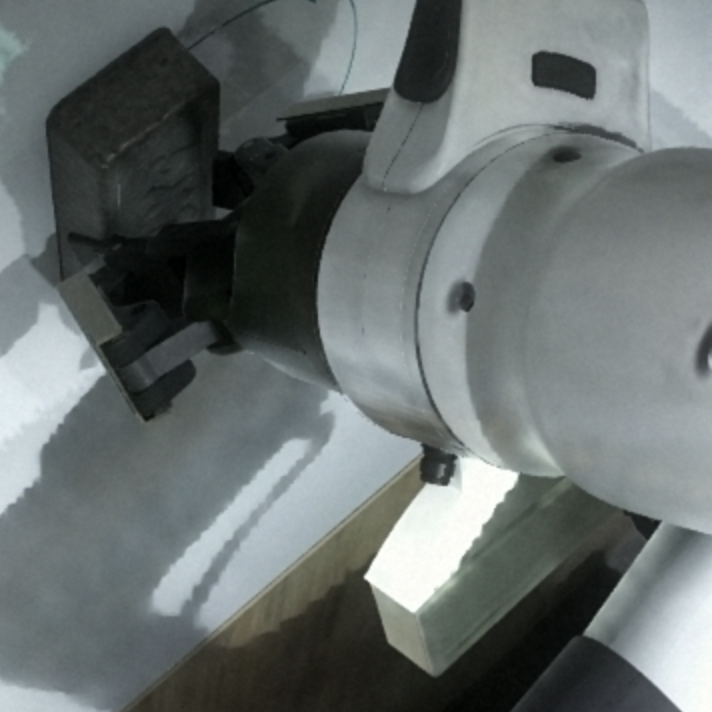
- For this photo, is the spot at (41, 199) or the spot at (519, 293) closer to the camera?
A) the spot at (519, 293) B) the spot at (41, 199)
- A)
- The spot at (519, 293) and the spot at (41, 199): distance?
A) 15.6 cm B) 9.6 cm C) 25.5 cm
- C)
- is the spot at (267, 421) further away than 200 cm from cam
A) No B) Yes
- A)
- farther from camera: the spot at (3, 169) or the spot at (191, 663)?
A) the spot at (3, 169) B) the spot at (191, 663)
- B)
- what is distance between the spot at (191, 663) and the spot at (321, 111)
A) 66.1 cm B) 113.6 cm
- A)
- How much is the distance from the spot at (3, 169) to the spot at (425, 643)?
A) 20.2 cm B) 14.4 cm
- A)
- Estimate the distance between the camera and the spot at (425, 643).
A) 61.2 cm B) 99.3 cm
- A)
